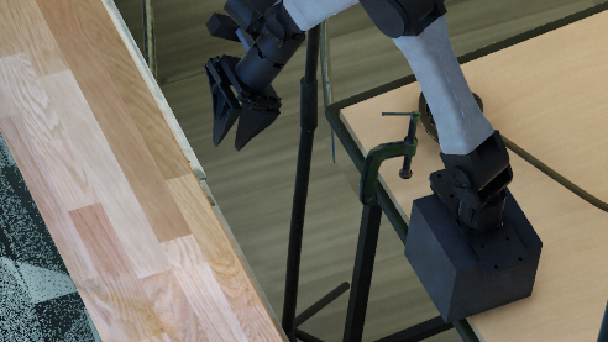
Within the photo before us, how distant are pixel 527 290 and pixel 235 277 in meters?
0.45

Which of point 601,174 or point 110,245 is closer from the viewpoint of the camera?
point 110,245

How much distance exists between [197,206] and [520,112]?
60.8 cm

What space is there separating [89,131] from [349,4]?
1.467 ft

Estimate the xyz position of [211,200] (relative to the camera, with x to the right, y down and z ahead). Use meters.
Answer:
(-0.133, 0.043, 4.374)

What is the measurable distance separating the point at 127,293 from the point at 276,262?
48.74 inches

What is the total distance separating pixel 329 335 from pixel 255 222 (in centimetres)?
28.0

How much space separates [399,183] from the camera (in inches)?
179.78

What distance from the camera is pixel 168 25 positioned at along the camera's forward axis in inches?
228.16

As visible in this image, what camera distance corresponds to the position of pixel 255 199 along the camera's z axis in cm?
553.6

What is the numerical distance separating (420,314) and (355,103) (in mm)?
804

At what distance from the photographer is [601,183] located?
4.59 meters

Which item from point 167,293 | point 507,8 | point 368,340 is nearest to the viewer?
point 167,293

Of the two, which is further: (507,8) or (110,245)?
(507,8)

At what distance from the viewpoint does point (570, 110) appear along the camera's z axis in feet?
15.35

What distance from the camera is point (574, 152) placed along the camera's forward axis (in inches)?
182.01

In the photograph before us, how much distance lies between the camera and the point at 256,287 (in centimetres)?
428.3

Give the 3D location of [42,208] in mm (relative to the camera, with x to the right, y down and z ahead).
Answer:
(-371, 53, 4309)

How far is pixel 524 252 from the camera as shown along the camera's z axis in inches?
169.96

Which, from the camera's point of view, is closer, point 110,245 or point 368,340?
point 110,245

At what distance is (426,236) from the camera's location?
4367 mm

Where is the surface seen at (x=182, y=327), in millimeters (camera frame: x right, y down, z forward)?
(-168, 217, 4193)

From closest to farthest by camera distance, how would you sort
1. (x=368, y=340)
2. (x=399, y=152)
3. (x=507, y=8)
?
(x=399, y=152), (x=368, y=340), (x=507, y=8)
